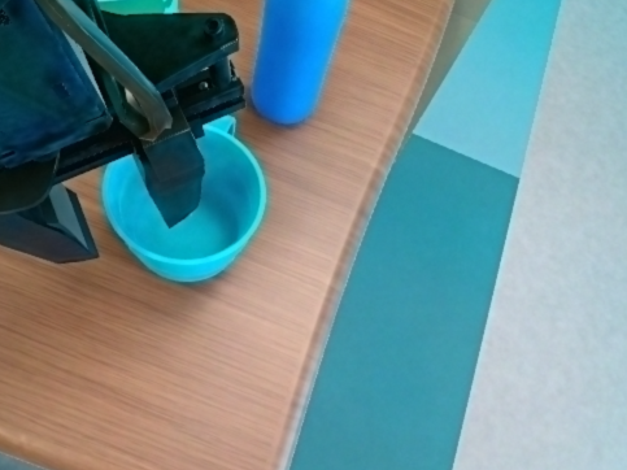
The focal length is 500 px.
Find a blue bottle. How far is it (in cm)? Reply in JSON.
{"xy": [295, 38], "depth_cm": 19.6}
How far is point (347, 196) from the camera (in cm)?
24.0
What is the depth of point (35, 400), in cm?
19.1
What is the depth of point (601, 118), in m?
1.231
